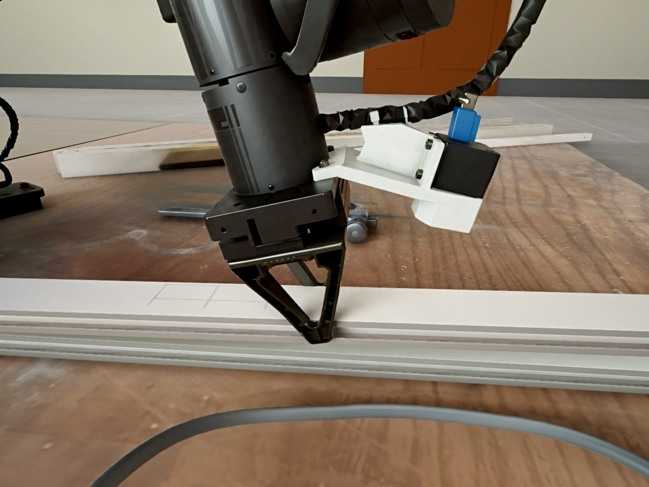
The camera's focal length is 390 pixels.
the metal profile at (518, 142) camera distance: 1.02 metres
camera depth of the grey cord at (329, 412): 0.22 metres
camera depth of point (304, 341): 0.25 metres
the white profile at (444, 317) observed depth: 0.24 metres
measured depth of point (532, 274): 0.39 metres
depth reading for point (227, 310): 0.25 metres
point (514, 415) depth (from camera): 0.23 metres
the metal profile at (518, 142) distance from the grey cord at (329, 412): 1.00 metres
